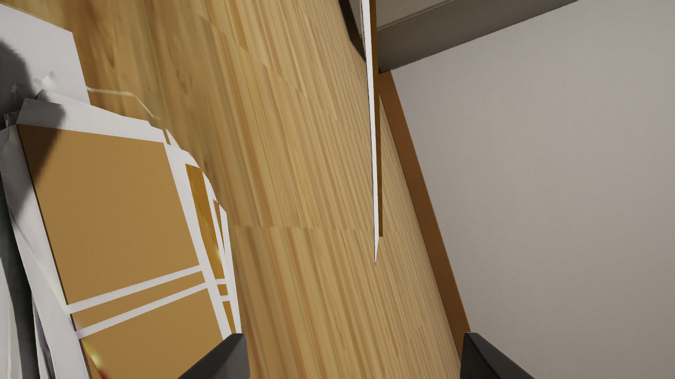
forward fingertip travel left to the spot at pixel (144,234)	260mm.
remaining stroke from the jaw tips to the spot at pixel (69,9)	355mm.
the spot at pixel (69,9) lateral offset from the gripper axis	Left by 234mm.
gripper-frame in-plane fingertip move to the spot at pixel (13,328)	Left by 189mm, down by 109mm.
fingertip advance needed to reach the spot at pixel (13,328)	137mm.
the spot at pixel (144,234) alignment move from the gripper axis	Left by 161mm, down by 116mm.
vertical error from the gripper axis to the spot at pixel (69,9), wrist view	Up by 44mm.
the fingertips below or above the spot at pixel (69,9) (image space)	Below.
